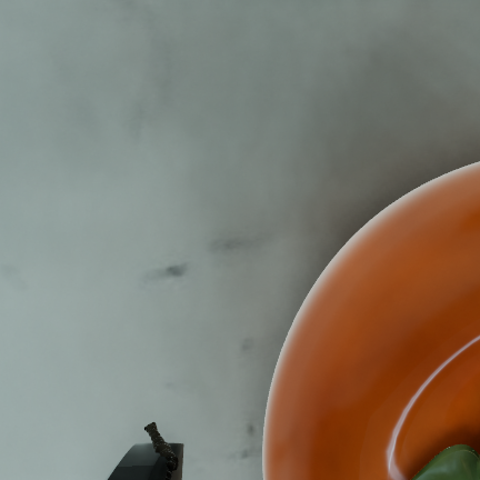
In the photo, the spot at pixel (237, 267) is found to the left of the gripper.
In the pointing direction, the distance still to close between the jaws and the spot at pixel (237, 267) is 5.4 cm.
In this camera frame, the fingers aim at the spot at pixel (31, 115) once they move up.
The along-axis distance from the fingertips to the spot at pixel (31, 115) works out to 6.0 cm.
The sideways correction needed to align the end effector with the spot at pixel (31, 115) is 8.0 cm left.
